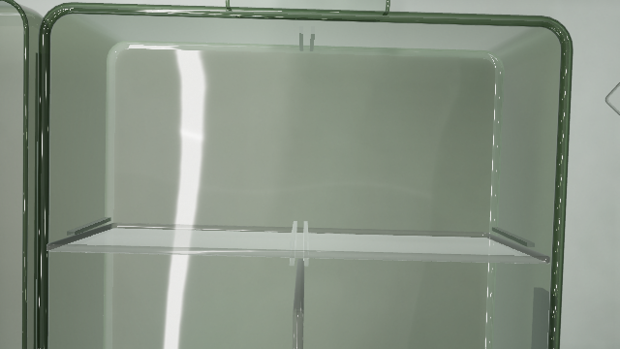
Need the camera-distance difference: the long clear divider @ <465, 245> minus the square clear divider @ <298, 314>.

around 7.0 centimeters

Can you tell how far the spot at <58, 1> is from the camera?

around 19.1 centimeters

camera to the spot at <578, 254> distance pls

around 19.6 centimeters

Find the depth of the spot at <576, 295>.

around 19.6 centimeters

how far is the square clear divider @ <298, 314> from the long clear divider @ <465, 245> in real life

around 8.2 centimeters

